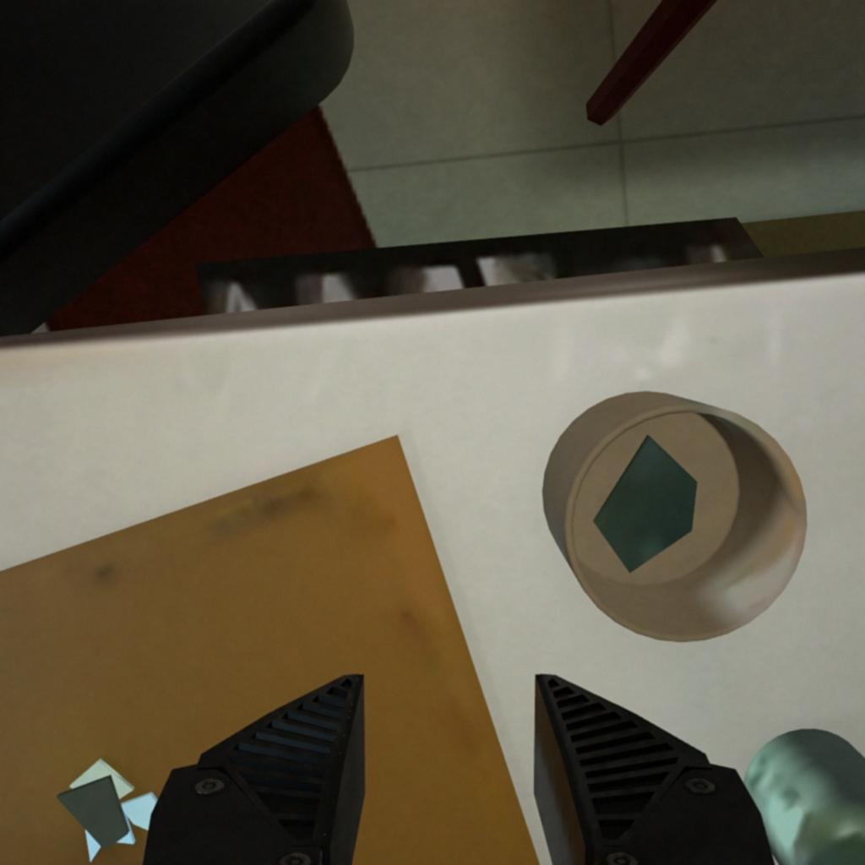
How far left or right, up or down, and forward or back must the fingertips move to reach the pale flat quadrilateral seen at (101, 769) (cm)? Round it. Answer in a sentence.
It needs 10 centimeters left, 4 centimeters down and 7 centimeters forward.
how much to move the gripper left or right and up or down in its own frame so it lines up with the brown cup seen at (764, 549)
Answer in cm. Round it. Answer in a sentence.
The alignment correction needed for the brown cup seen at (764, 549) in the end effector's frame is 8 centimeters right and 3 centimeters up.
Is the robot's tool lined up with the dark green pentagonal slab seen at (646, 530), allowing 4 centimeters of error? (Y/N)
N
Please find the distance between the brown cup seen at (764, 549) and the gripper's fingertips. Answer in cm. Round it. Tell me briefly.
10 centimeters away.
